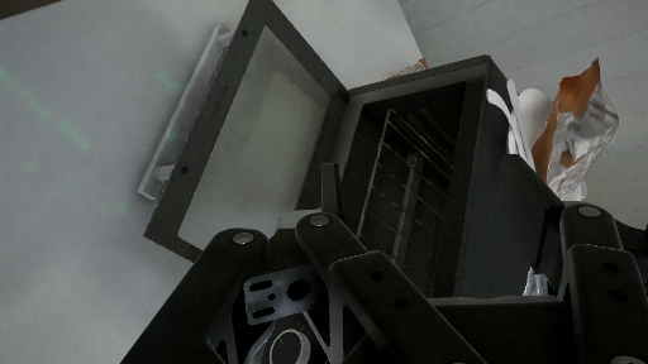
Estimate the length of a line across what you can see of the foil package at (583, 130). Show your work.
Actual size ≈ 6.3 cm
Opposite edges: (548, 113), (607, 142)
Apparent size = sqrt((607 - 548)^2 + (142 - 113)^2) = 66 px
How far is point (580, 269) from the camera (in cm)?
9.6
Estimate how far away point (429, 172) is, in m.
0.689
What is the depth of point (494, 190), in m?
0.465
